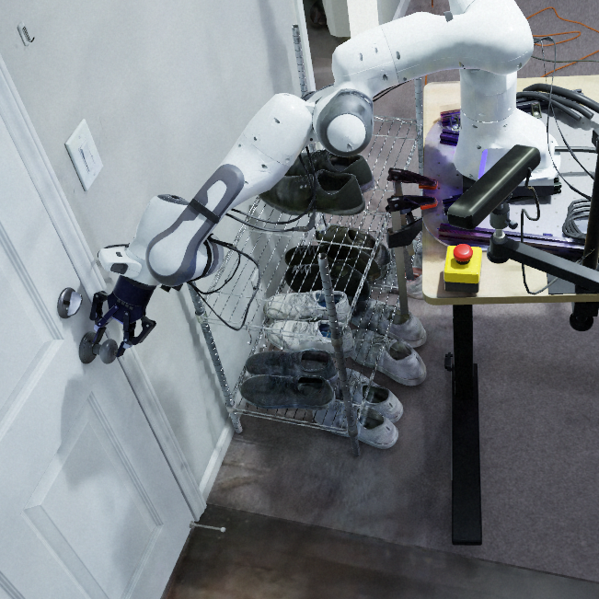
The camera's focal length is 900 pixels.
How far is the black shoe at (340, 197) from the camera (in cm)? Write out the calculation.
True span ≈ 12.5 cm
Endpoints: (340, 172), (340, 216)
Span in the image = 216 - 172 = 44 px
Depth = focal length × true span / span in the image = 900 × 12.5 / 44 = 255.7 cm
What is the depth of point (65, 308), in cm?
177.0
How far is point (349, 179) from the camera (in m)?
2.59
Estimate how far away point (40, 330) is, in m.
1.72
